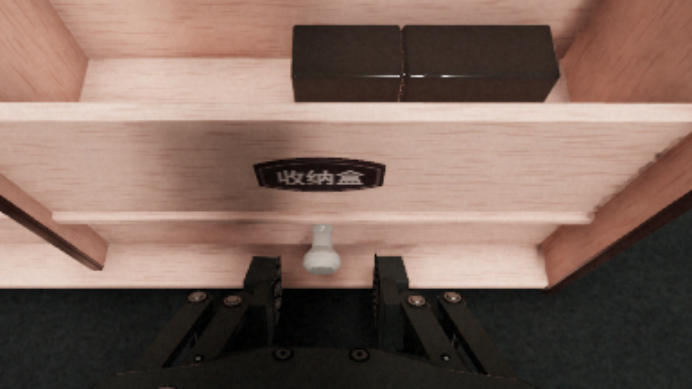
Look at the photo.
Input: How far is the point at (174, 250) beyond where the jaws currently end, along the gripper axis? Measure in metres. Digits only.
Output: 0.017
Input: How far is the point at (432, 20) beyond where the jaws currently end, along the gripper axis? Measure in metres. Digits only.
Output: 0.022
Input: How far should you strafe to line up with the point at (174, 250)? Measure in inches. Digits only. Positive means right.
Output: -2.2
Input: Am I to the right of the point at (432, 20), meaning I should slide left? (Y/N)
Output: N
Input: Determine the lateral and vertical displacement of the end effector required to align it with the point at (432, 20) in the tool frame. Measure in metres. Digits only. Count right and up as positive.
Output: [0.032, 0.076]
